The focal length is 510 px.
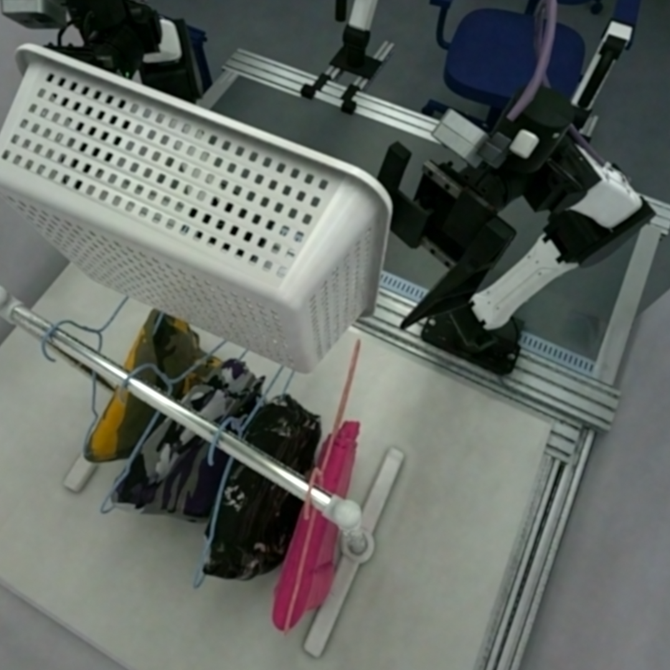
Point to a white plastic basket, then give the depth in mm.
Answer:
(292, 292), 364 mm

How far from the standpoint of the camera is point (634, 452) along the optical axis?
33.83 inches

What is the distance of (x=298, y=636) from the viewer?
2.881 ft

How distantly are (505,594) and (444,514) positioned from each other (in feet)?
0.552

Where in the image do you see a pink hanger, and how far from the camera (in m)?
(305, 515), 0.525 m

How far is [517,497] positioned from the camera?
0.960 metres

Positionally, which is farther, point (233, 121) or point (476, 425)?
point (476, 425)

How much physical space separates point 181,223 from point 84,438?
792 millimetres

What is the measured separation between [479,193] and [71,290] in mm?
1002

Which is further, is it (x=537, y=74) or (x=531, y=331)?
(x=531, y=331)

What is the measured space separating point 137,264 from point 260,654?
731mm

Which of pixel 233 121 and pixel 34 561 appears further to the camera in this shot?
pixel 34 561

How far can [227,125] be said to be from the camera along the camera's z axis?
37.0 cm

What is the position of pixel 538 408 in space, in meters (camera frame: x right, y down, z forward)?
(0.417, 0.148, 1.046)

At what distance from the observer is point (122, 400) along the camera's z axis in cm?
57.9

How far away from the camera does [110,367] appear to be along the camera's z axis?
57.3 centimetres

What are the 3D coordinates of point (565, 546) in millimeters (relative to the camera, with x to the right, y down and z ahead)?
(431, 394, 966)

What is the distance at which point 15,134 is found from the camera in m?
0.402

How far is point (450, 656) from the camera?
0.864 metres
